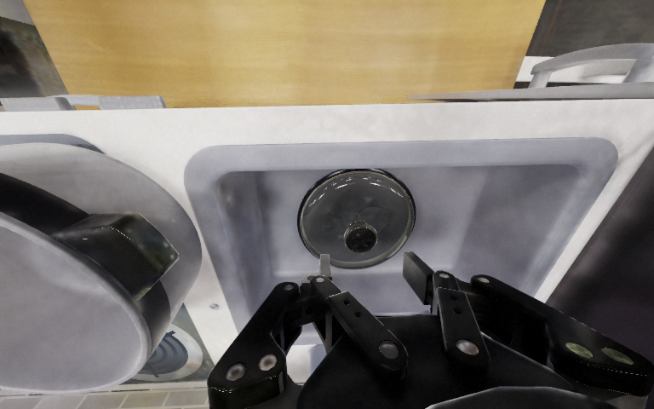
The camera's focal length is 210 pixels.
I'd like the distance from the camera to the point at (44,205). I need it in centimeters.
about 7.0 centimeters

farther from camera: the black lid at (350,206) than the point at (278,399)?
yes

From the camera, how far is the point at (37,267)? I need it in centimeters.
about 13.6 centimeters

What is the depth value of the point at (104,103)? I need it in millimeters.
about 145 millimeters

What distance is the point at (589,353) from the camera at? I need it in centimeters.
about 6.8 centimeters

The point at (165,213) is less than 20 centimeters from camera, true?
yes

